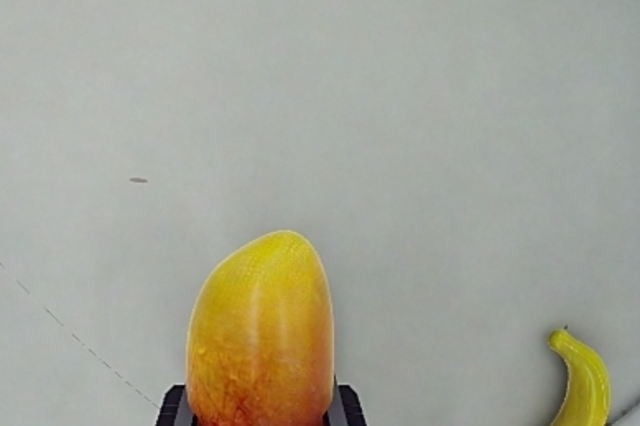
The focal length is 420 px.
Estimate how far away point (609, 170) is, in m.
0.16
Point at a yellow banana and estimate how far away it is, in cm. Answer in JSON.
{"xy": [586, 372], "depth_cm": 18.6}
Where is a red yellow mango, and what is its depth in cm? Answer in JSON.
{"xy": [270, 341], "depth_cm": 10.2}
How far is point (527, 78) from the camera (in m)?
0.15
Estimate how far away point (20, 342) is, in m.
0.20
